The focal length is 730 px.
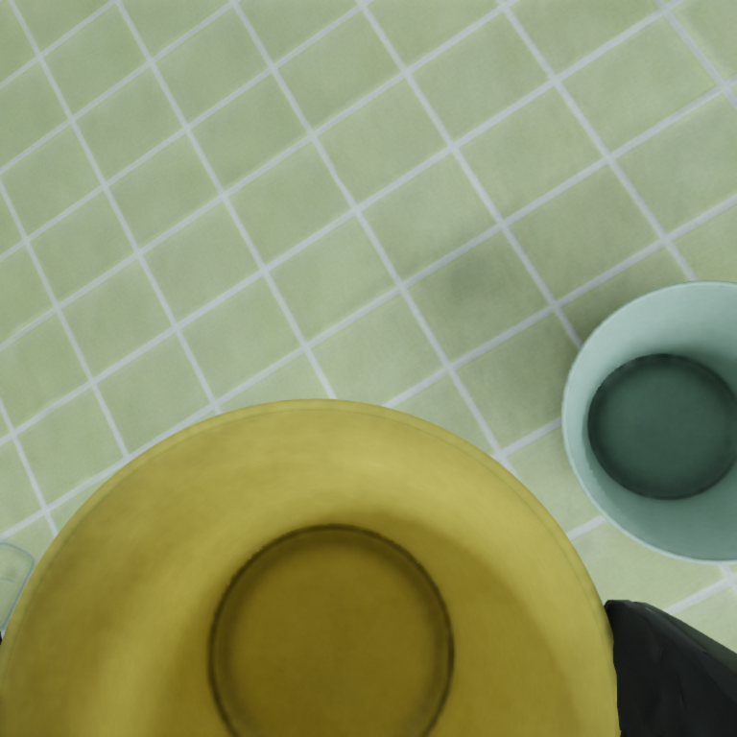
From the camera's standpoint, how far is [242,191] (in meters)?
0.325

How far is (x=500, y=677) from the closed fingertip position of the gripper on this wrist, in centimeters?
4.9

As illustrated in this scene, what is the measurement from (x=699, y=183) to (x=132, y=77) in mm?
257

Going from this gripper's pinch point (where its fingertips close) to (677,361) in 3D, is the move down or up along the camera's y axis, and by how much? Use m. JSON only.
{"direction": "up", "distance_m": 0.041}

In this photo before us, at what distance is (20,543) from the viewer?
33.4 cm

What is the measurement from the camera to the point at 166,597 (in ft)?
0.432

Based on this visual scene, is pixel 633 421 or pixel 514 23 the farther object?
pixel 514 23

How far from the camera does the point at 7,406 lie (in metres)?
0.344

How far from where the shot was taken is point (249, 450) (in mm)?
107

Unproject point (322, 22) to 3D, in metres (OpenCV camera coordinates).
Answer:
(-0.020, -0.154, 0.325)

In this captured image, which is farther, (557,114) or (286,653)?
(557,114)

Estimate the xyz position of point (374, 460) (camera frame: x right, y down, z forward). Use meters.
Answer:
(0.001, 0.014, 0.115)

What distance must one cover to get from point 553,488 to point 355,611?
0.457 ft

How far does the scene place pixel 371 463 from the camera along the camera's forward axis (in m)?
0.117

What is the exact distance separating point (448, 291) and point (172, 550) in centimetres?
19.7

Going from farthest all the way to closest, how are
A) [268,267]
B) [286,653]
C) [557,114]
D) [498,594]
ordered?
[268,267]
[557,114]
[286,653]
[498,594]

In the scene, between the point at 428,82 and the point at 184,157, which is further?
the point at 184,157

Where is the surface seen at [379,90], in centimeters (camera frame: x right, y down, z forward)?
(0.5, -12.0, 31.5)

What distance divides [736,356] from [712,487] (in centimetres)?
5.0

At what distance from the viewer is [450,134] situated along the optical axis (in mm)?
305

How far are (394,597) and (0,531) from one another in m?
0.248

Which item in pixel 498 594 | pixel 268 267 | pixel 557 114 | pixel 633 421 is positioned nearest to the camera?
pixel 498 594

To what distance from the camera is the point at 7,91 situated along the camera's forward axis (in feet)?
1.187

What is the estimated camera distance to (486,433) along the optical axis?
0.949ft

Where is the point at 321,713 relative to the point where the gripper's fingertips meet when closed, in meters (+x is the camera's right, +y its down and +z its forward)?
(-0.003, 0.036, 0.063)

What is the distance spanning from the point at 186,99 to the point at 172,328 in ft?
0.352

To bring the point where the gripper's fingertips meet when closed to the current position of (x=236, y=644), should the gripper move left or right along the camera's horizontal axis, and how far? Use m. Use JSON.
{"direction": "left", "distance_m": 0.022}
